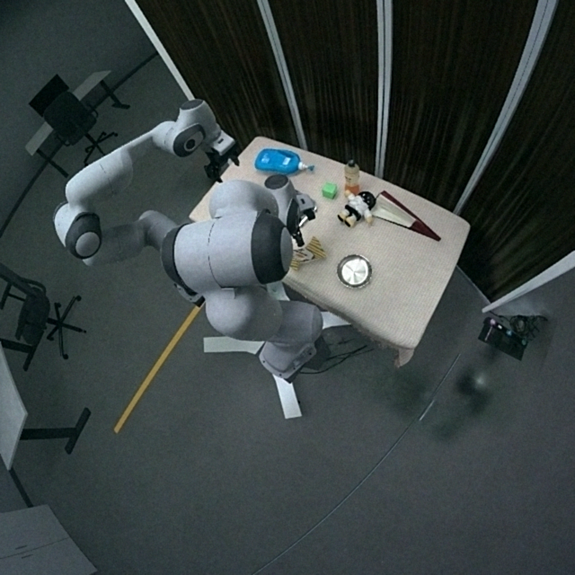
Query: What's the length of the vector from the silver plate at (358, 276) to the orange drink bottle at (349, 175), in meters?
Result: The distance is about 0.406m.
Query: Farther one, the spot at (87, 256) or the blue detergent bottle at (277, 163)?
Result: The blue detergent bottle at (277, 163) is deeper.
Query: Find the distance between the plush doll at (362, 204) and the blue detergent bottle at (277, 163). I need it in meters.
Result: They're about 0.458m apart.
